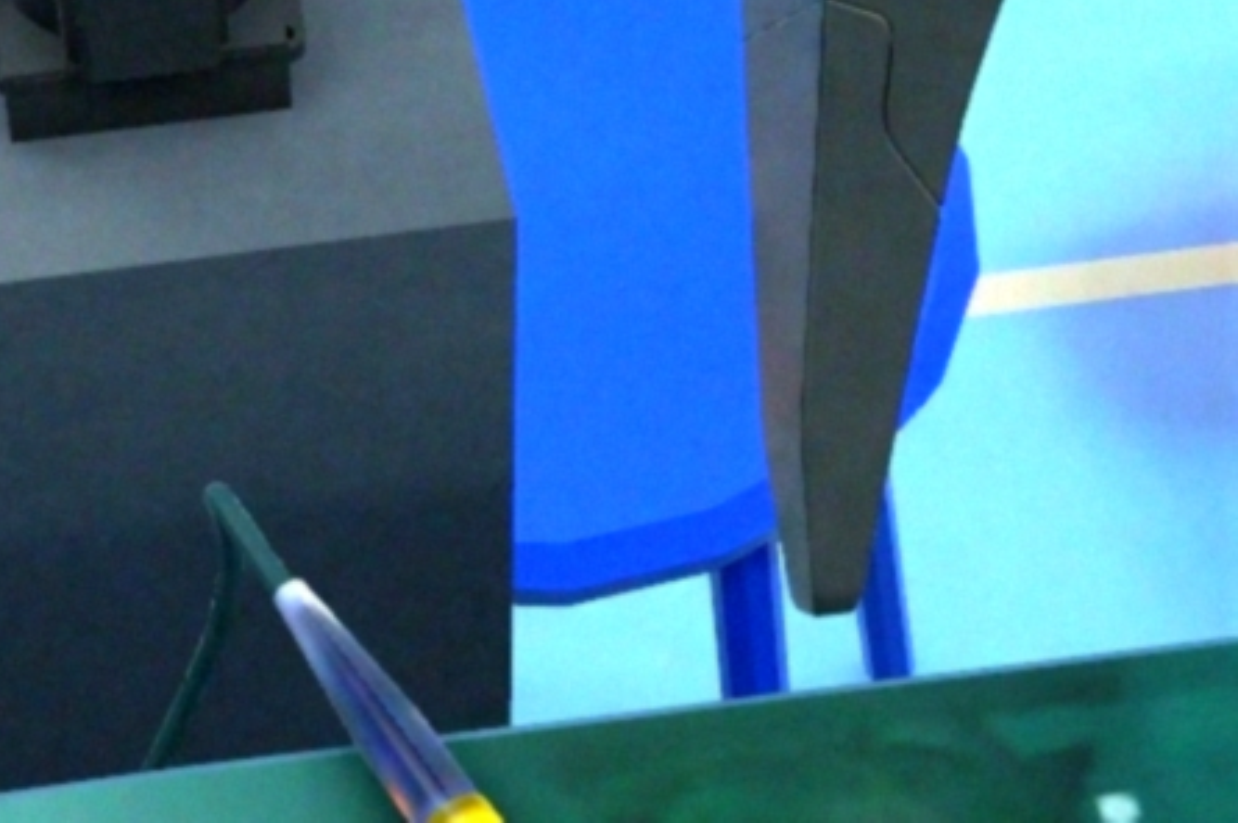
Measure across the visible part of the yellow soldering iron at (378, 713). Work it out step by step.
Physical size ≈ 1.2 cm
Edges: (350, 735), (403, 695)
Size in the image = sqrt((403 - 350)^2 + (735 - 695)^2) = 66 px
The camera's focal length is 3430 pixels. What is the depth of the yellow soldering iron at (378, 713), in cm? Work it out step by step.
Distance from the camera = focal length * physical size / size in the image = 3430 * 1.2 / 66 = 62.4 cm
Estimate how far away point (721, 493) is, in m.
1.018
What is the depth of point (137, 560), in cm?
75.5
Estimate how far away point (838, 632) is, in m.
1.519
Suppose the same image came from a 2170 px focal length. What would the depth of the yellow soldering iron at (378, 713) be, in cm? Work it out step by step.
Distance from the camera = focal length * physical size / size in the image = 2170 * 1.2 / 66 = 39.5 cm
